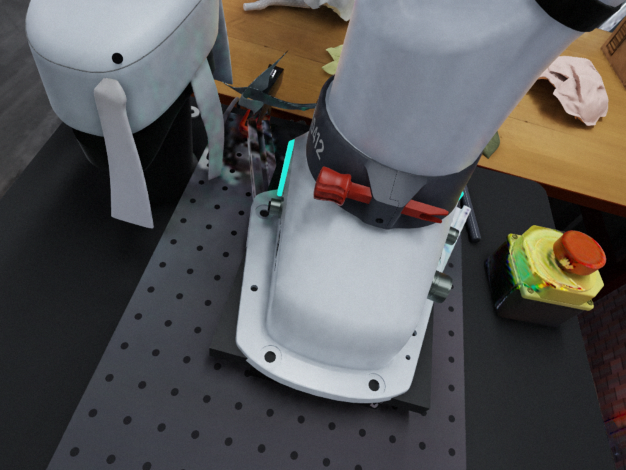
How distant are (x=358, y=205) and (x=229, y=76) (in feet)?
0.856

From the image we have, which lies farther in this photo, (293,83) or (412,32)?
(293,83)

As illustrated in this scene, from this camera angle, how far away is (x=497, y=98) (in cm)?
21.6

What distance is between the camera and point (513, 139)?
676 millimetres

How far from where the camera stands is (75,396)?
328 millimetres

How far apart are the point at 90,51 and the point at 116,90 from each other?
0.077 ft

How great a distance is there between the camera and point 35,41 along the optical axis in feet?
0.797

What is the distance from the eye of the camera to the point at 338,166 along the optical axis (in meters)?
0.265

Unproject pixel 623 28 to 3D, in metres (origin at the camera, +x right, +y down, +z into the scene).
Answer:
(0.640, -0.426, 0.872)

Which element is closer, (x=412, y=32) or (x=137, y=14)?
(x=412, y=32)

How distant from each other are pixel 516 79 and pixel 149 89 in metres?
0.216

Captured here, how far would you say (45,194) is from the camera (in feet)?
1.405

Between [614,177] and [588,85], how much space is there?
16.6cm

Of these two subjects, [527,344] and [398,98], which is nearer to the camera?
[398,98]

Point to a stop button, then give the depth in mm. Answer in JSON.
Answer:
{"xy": [553, 259], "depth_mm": 397}

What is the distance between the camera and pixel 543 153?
67.0 centimetres

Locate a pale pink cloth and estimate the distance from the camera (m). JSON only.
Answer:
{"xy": [574, 93], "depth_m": 0.706}

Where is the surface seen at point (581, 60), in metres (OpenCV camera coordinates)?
(0.484, -0.314, 0.763)

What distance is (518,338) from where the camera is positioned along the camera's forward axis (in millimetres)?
427
